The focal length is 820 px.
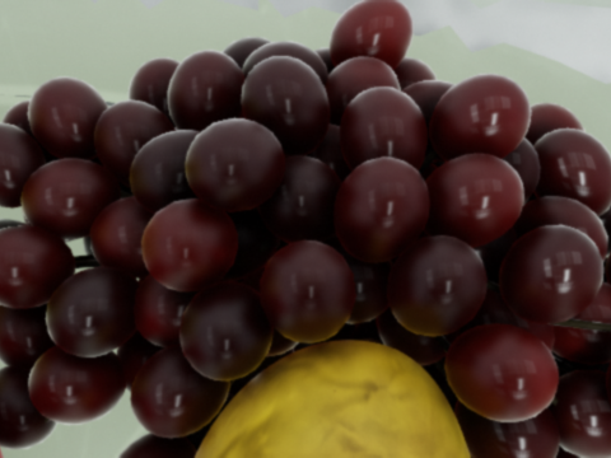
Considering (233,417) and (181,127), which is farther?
(181,127)

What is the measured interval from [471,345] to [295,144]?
54mm

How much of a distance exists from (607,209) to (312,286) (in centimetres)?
7.9

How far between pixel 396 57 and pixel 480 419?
0.283 ft

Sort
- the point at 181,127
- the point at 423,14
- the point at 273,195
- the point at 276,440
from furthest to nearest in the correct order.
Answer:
the point at 423,14, the point at 181,127, the point at 273,195, the point at 276,440

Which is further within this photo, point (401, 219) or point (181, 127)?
point (181, 127)

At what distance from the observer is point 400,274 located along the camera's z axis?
0.511ft

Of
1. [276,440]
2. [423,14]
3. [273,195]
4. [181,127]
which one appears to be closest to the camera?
[276,440]

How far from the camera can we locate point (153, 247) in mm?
156

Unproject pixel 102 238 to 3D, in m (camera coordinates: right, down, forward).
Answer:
(-0.044, 0.002, 0.176)

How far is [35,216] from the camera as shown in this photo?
0.587 ft

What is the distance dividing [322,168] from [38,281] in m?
0.07

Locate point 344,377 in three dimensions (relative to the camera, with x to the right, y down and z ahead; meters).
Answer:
(0.007, 0.027, 0.151)

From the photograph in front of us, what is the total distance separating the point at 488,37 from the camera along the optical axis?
23.3cm

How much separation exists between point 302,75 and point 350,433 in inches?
2.86

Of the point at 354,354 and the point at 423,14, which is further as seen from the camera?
the point at 423,14

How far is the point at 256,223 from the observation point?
17.4 centimetres

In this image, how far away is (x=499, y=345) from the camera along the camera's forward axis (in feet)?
0.50

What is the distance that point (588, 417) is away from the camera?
16.4cm

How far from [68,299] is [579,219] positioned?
0.11m

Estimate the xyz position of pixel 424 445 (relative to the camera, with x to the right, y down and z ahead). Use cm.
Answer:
(2.1, 3.8, 14.5)

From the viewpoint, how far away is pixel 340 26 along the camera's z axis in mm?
196

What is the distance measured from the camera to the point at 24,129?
0.20 m
